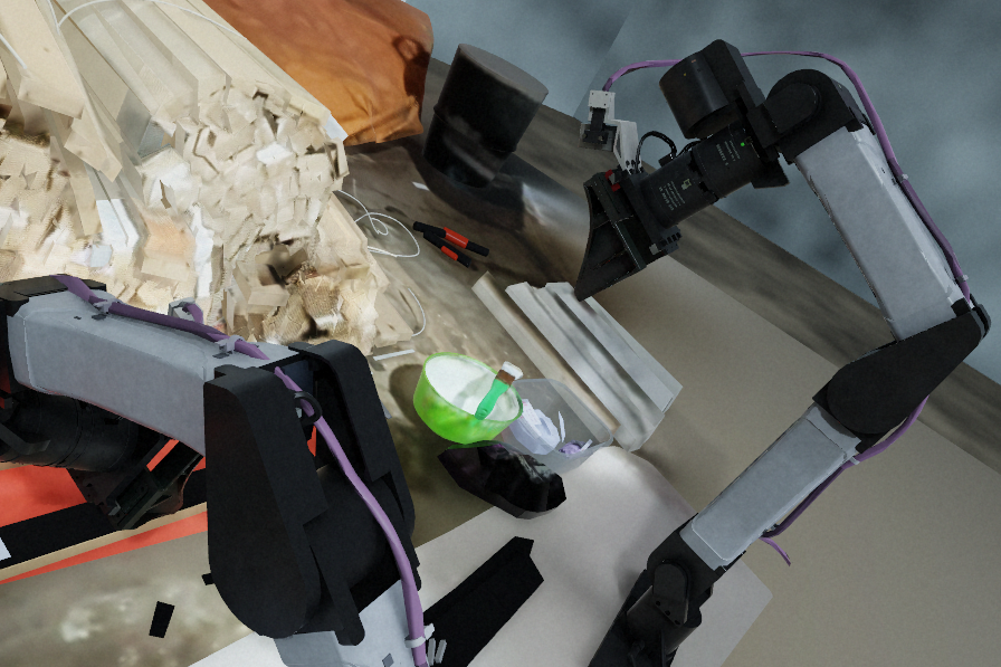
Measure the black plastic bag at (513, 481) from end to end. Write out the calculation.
True size ≈ 15.7 cm
Endpoints: (450, 446), (557, 506)
Size in pixels = sqrt((557 - 450)^2 + (506 - 446)^2) = 123 px
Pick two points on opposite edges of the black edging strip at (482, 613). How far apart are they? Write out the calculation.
True size ≈ 6.3 cm
Endpoints: (454, 588), (500, 629)
Size in pixels = sqrt((500 - 454)^2 + (629 - 588)^2) = 62 px
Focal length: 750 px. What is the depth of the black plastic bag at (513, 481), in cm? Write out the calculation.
Depth = focal length * true size / size in pixels = 750 * 15.7 / 123 = 95.7 cm
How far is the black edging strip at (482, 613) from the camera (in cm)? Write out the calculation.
Depth = focal length * true size / size in pixels = 750 * 6.3 / 62 = 76.2 cm
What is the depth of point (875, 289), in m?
0.633
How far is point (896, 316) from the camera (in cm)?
62.1
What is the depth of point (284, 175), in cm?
83.2
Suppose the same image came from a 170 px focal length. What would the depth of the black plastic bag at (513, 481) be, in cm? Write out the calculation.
Depth = focal length * true size / size in pixels = 170 * 15.7 / 123 = 21.7 cm
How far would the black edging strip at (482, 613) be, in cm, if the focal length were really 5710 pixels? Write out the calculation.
Depth = focal length * true size / size in pixels = 5710 * 6.3 / 62 = 580.2 cm
